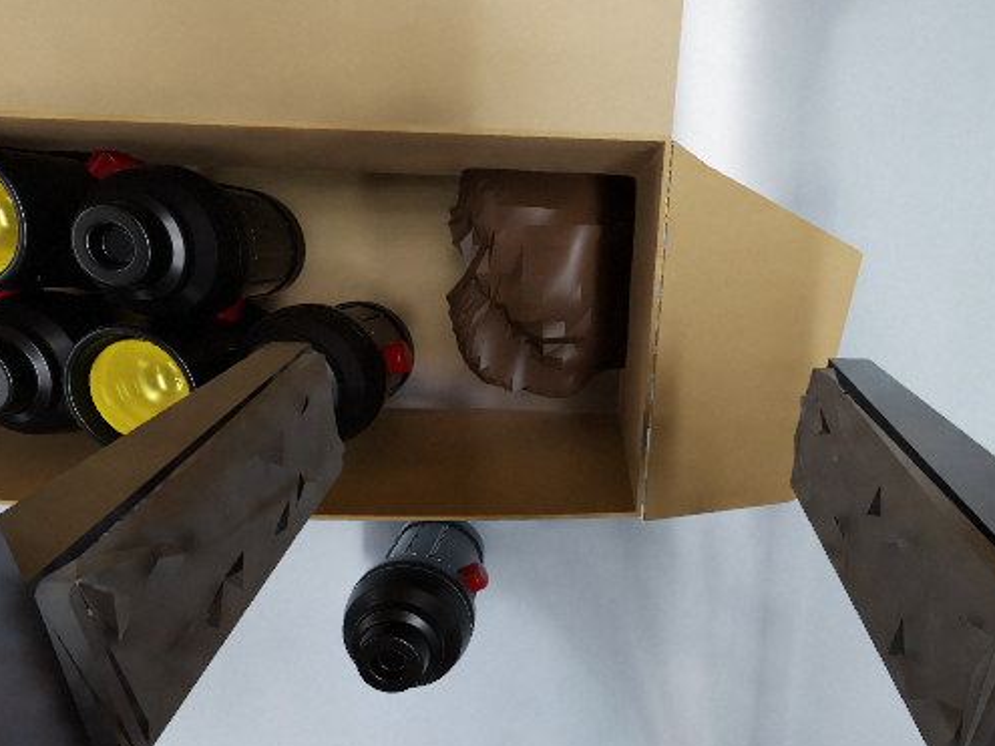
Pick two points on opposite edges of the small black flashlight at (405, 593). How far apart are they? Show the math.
Real size ≈ 3.8 cm
Edges: (372, 565), (468, 645)
Size in the image = √((468 − 372)² + (645 − 565)²) = 125 px
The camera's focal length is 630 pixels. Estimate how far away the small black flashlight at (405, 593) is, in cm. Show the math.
Distance from the camera = focal length × real size ÷ size in the image = 630 × 3.8 ÷ 125 = 19.2 cm
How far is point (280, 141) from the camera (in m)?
0.141
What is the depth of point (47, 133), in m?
0.142
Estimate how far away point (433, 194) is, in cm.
20.4
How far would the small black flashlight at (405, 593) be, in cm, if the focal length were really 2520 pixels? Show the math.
Distance from the camera = focal length × real size ÷ size in the image = 2520 × 3.8 ÷ 125 = 76.6 cm
